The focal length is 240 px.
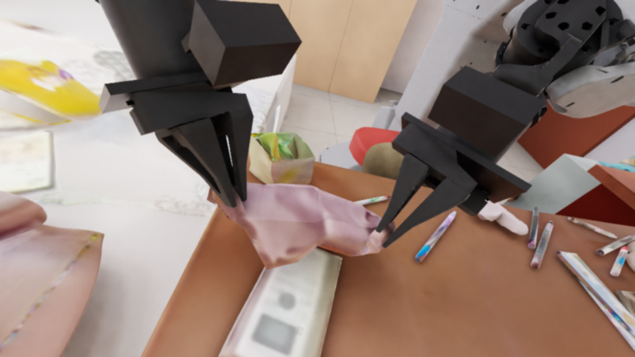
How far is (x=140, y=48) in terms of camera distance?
0.468 ft

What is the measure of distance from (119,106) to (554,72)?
298 millimetres

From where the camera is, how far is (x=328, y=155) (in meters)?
1.11

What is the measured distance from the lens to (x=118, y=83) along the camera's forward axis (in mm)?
124

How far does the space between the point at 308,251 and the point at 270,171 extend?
0.14m

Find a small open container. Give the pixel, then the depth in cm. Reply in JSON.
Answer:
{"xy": [266, 158], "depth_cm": 31.3}

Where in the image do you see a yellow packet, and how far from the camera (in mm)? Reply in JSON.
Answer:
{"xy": [22, 79], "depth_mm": 703}

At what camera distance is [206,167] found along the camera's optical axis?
0.562ft

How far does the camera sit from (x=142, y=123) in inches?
5.29

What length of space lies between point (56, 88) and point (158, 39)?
3.104 feet

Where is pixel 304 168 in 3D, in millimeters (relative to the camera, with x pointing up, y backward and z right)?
(14, -343, -18)

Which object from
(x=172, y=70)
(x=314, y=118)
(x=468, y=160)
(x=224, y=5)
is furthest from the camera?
(x=314, y=118)

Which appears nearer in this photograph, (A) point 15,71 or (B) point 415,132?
(B) point 415,132

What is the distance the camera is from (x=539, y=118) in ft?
0.61

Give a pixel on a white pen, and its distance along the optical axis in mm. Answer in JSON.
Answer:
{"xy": [609, 246], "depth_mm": 431}

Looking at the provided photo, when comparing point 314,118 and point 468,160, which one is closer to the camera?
point 468,160

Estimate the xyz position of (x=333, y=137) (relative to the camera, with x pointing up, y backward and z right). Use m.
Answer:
(0.330, -1.898, 0.131)

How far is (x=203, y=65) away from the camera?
4.26 inches

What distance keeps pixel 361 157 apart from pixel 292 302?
385mm

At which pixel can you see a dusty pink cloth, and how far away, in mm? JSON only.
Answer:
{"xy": [272, 211], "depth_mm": 218}

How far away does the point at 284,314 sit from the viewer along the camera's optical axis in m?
0.22
